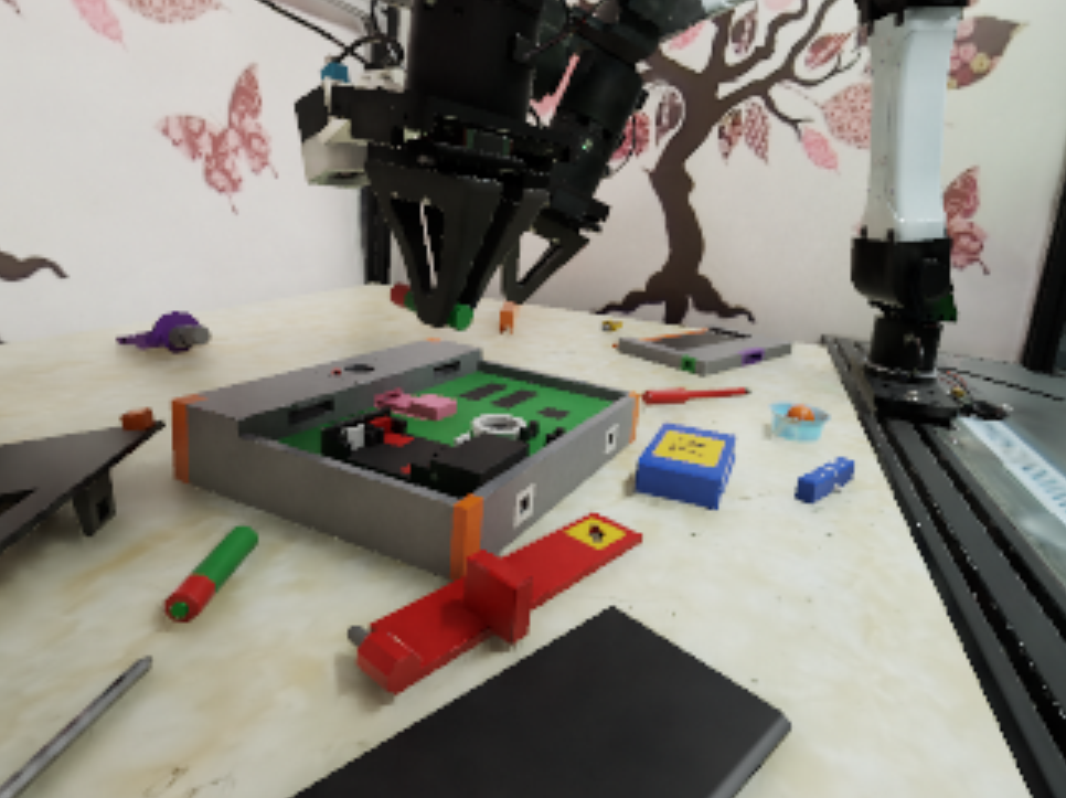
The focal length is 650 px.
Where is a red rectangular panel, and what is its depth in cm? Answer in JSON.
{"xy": [455, 630], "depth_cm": 24.1}
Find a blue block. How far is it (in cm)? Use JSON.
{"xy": [667, 471], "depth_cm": 37.3}
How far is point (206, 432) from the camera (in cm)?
32.3
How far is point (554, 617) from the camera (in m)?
0.264
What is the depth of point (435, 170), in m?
0.282
